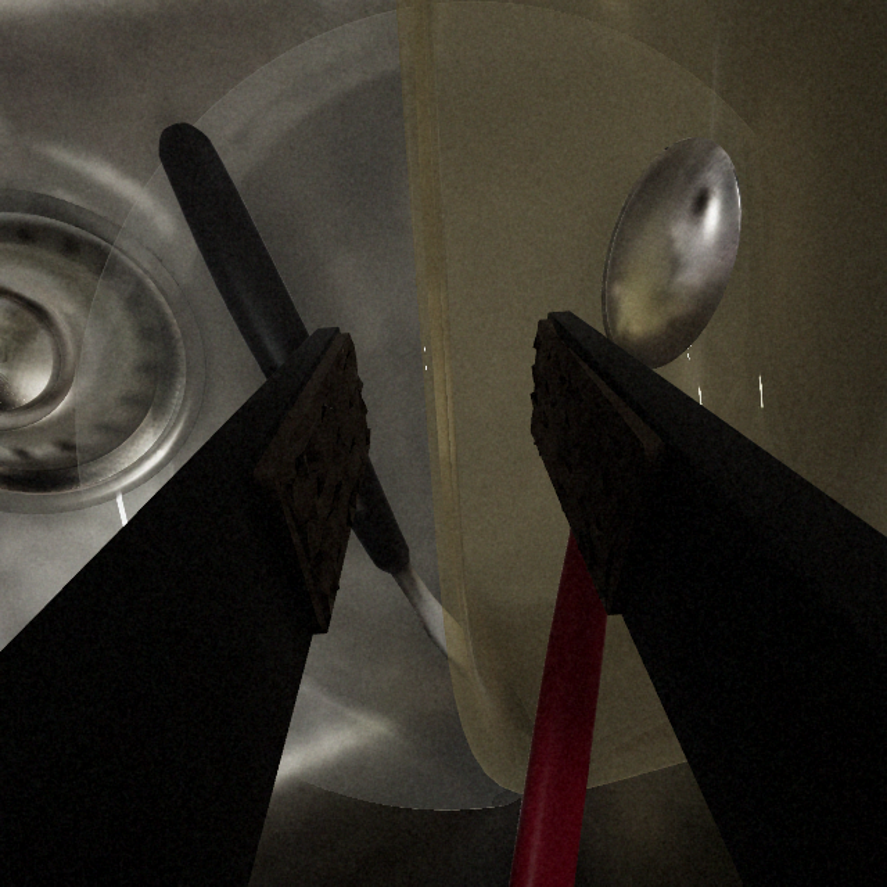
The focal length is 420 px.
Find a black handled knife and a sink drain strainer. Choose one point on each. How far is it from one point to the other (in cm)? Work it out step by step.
Black handled knife: pixel (269, 333), depth ≈ 9.4 cm
Sink drain strainer: pixel (75, 218), depth ≈ 11.1 cm
Offset across the image ≈ 6.8 cm
Depth offset = 11.1 - 9.4 = 1.7 cm
Straight-line distance = sqrt(offset across the image^2 + depth offset^2) = sqrt(6.8^2 + 1.7^2) = 7.0 cm
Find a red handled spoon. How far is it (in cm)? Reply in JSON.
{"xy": [657, 287], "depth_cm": 12.1}
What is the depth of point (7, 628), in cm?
12.1
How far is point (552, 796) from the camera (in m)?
0.089
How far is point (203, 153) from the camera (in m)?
0.087
